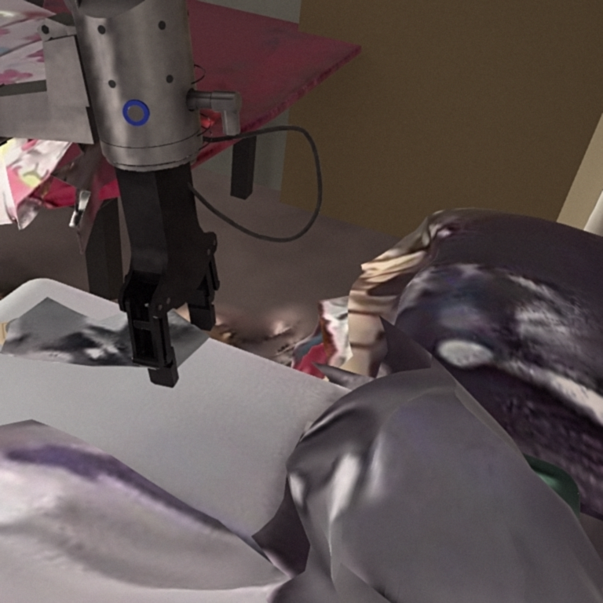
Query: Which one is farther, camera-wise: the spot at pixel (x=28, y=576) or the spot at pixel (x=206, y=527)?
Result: spot at pixel (x=206, y=527)
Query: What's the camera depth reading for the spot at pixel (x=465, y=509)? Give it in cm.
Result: 27.9
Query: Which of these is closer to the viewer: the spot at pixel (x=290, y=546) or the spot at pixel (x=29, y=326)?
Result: spot at pixel (x=290, y=546)
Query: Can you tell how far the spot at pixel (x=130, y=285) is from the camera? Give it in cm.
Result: 38.3
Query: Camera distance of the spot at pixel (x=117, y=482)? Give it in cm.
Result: 39.7
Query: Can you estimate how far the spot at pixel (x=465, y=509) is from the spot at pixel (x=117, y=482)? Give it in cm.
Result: 22.4
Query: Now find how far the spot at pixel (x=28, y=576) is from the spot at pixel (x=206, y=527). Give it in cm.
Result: 11.0
